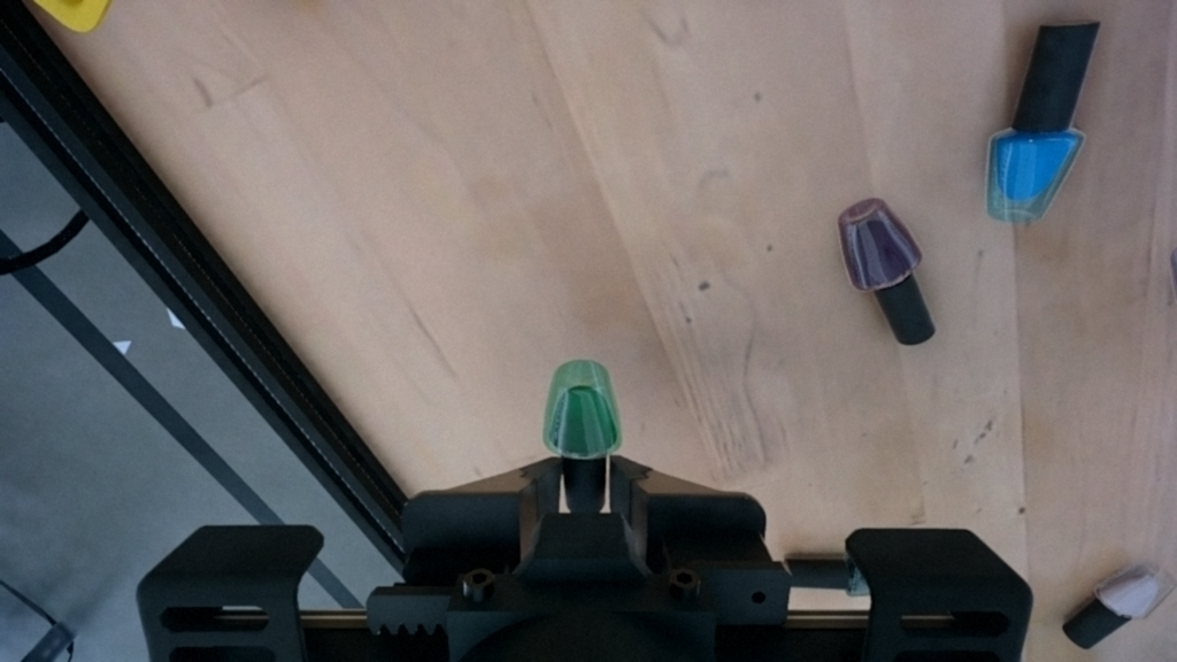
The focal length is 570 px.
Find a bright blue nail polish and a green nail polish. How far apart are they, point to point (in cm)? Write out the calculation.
Bright blue nail polish: pixel (1013, 183), depth ≈ 19.2 cm
Green nail polish: pixel (593, 424), depth ≈ 17.4 cm
Offset in the image plane ≈ 16.3 cm
Depth offset = 19.2 − 17.4 = 1.8 cm
Total distance = √(offset in the image plane² + depth offset²) = √(16.3² + 1.8²) = 16.4 cm
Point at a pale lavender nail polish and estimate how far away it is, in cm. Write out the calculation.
Pixel: (1124, 589)
Edges: (1112, 610), (1158, 564)
Apparent size = √((1158 − 1112)² + (610 − 564)²) = 65 px
Actual size ≈ 3.4 cm
Distance = focal length × actual size ÷ apparent size = 570 × 3.4 ÷ 65 = 29.8 cm
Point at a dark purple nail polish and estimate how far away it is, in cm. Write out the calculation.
Pixel: (874, 222)
Edges: (864, 200), (892, 285)
Apparent size = √((892 − 864)² + (285 − 200)²) = 89 px
Actual size ≈ 3.3 cm
Distance = focal length × actual size ÷ apparent size = 570 × 3.3 ÷ 89 = 21.1 cm
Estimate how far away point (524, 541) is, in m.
0.143
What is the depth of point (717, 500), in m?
0.135
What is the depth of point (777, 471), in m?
0.284
